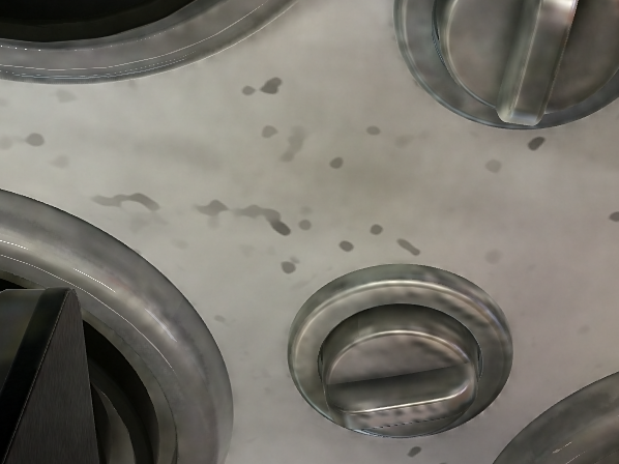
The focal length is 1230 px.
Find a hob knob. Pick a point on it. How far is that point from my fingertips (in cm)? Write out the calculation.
Where the fingertips would meet: pixel (453, 352), depth ≈ 10.1 cm
Hob knob: pixel (410, 350), depth ≈ 27.7 cm
Forward = object depth − fingertip depth = 27.7 − 10.1 = 17.6 cm
Right of the fingertips ≈ 0.4 cm
Down from the fingertips ≈ 2.8 cm
Straight-line distance = √(forward² + right² + down²) = √(17.6² + 0.4² + 2.8²) = 17.8 cm
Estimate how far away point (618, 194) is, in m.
0.266
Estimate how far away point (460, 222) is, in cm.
27.1
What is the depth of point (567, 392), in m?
0.301
